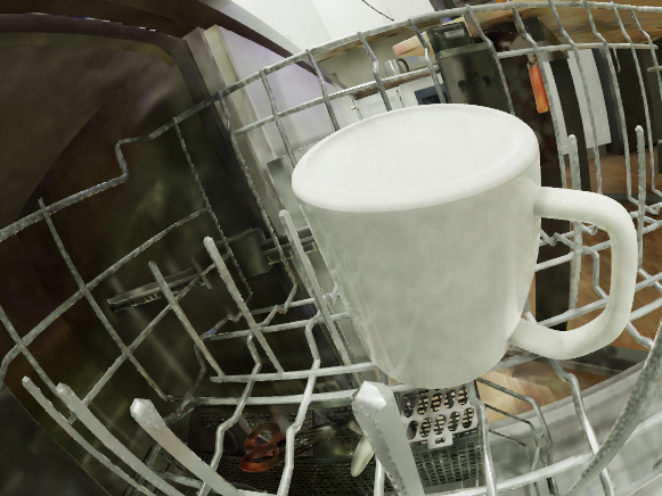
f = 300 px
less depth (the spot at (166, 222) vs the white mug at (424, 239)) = white mug at (424, 239)
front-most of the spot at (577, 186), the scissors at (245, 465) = spot at (577, 186)
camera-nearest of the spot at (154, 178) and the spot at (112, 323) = spot at (154, 178)
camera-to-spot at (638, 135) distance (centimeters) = 7.6
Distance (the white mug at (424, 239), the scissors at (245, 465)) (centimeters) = 35.3
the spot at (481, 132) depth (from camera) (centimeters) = 8.3
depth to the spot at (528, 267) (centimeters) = 7.9
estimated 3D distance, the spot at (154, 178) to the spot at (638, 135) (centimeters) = 39.2
